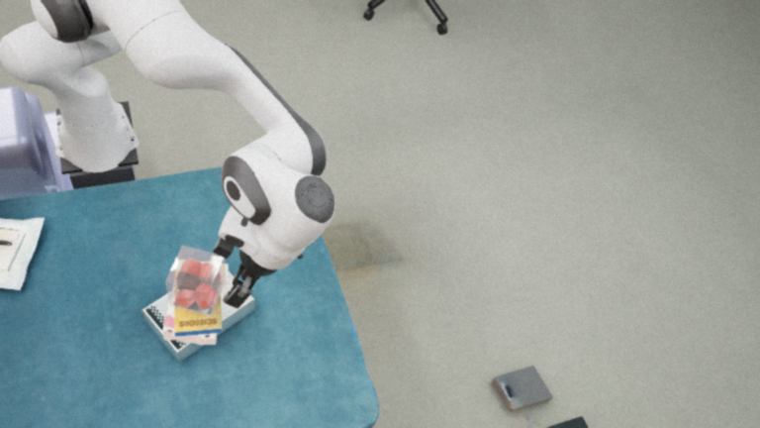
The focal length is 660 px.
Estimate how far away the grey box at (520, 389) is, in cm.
223.3
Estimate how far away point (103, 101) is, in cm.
142.7
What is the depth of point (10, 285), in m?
1.34
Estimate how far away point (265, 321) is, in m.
1.41
